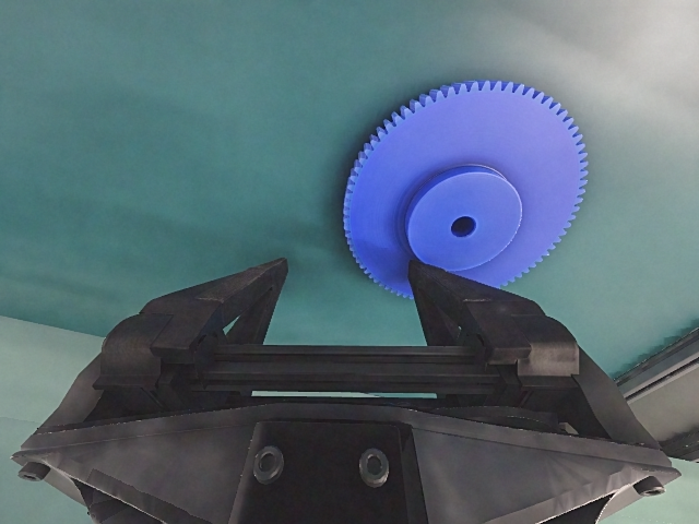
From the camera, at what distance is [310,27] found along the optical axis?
0.364ft

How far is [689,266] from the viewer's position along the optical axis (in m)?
0.17

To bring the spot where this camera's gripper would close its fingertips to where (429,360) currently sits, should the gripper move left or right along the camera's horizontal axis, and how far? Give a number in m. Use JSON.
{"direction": "right", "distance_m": 0.028}

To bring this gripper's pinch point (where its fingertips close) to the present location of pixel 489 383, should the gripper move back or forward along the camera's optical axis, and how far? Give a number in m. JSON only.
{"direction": "back", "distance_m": 0.076}

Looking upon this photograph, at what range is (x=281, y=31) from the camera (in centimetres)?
11.2

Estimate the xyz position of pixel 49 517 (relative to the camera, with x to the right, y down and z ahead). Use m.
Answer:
(-0.164, 0.140, 0.144)

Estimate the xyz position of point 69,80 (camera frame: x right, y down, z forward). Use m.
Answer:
(-0.132, -0.086, 0.125)

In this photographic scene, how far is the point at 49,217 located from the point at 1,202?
0.03m

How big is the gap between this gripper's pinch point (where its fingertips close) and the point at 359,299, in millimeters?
47

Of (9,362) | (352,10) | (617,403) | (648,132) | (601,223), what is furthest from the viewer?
(9,362)

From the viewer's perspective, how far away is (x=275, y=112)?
5.10 inches

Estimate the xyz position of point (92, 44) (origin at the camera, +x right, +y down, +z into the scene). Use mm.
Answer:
(-114, -96, 117)

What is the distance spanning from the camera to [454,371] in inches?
3.13

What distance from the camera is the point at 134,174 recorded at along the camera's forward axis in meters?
0.15

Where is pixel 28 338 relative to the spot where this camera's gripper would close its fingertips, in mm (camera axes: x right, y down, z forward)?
(-224, 52, 25)

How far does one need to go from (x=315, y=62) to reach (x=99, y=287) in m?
0.22

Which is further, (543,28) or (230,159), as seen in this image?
(230,159)

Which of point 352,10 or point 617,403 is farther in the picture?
point 352,10

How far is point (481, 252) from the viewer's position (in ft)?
0.47

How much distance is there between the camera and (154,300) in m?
0.09

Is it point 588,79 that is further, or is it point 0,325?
point 0,325

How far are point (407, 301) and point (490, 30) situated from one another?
15.5 centimetres

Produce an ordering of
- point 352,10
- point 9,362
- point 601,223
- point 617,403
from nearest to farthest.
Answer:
point 617,403 < point 352,10 < point 601,223 < point 9,362

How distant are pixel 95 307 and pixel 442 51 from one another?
293 millimetres

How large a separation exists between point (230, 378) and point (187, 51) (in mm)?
139

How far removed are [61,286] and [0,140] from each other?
0.354 feet

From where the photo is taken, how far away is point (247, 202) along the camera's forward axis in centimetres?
15.7
